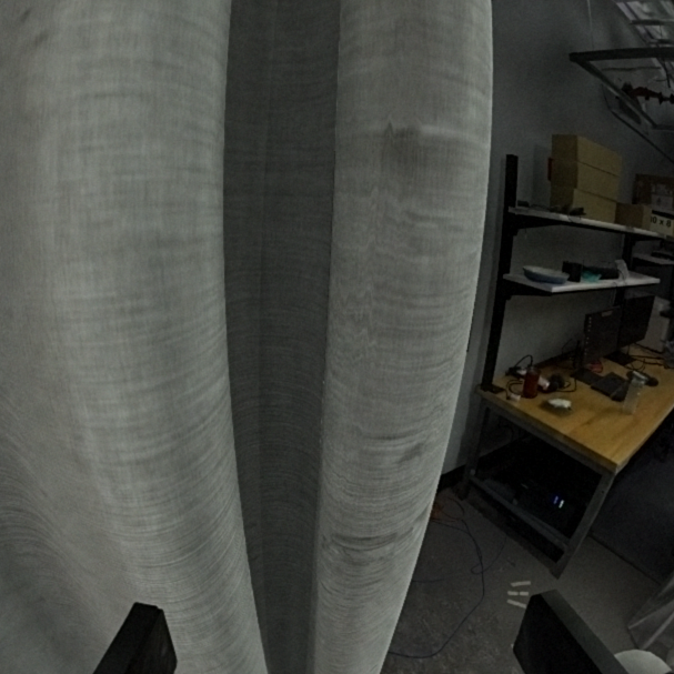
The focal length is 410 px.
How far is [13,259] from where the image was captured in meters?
0.10

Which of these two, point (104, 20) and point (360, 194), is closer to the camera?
point (104, 20)

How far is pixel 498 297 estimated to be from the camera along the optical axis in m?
1.90

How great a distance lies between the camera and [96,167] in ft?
0.30

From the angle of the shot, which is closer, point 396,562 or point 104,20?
point 104,20

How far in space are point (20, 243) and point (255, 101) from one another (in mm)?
177

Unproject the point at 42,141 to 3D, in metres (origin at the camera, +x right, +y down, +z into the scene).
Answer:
(-0.084, -0.056, 0.085)

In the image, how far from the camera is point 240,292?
25.5cm

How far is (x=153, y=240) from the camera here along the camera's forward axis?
0.11 meters

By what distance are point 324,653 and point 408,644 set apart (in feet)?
5.17

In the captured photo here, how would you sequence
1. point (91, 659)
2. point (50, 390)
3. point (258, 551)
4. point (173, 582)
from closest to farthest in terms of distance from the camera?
point (50, 390) < point (173, 582) < point (91, 659) < point (258, 551)

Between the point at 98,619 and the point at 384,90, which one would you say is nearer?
the point at 384,90

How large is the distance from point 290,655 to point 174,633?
0.41m

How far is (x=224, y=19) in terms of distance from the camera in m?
0.12

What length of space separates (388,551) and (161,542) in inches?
5.47

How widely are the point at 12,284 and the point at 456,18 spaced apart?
0.609 ft

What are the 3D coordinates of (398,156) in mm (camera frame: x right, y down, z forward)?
(23, -66, 137)

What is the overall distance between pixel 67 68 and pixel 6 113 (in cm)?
3.0

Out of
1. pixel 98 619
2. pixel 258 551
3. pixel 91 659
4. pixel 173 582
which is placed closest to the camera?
pixel 173 582

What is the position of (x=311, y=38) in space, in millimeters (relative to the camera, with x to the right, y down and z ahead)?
(-14, -186, 204)

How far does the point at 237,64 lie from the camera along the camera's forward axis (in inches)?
7.94

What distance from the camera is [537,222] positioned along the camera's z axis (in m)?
1.65

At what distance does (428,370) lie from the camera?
171mm
